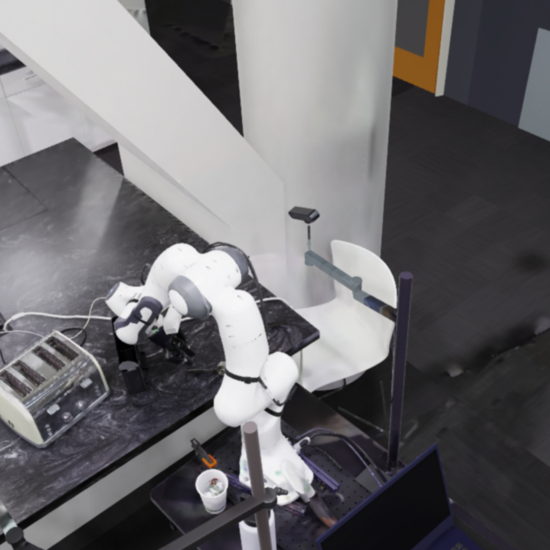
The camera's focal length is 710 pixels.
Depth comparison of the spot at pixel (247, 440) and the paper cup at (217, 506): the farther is the paper cup at (217, 506).
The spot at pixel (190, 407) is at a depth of 2.20 m.
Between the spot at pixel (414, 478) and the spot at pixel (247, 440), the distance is 0.50 m.
